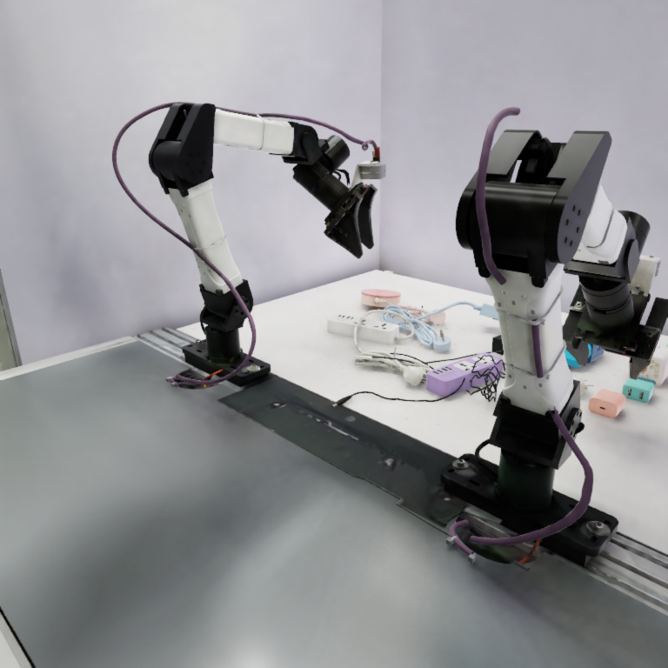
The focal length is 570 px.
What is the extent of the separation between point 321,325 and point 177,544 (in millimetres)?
729

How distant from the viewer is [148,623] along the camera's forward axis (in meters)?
0.55

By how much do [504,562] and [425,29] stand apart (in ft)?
4.35

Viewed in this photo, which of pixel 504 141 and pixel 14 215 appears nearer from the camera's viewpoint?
pixel 504 141

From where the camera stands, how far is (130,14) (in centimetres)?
109.7

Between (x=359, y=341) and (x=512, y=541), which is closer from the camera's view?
(x=512, y=541)

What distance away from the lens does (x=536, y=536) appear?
1.814 feet

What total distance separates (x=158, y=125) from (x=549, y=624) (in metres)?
1.12

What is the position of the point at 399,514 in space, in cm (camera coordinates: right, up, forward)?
(8.0, -21.9, 69.4)

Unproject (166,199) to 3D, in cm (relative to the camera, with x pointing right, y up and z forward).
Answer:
(-36.4, 29.2, 124.7)

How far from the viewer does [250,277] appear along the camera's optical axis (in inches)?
57.56

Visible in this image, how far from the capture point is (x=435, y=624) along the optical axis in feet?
1.79

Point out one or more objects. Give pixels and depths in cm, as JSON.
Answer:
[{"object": "white power strip", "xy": [384, 328], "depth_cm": 121.1}, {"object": "pink plug adapter", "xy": [611, 406], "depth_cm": 89.7}, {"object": "small cyan plug adapter", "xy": [637, 387], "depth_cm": 94.8}]

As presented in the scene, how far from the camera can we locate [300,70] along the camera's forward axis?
1.41 meters

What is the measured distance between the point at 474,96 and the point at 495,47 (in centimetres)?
11.6

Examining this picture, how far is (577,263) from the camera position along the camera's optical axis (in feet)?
2.21

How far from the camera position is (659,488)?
738 mm

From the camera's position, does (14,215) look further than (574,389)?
Yes
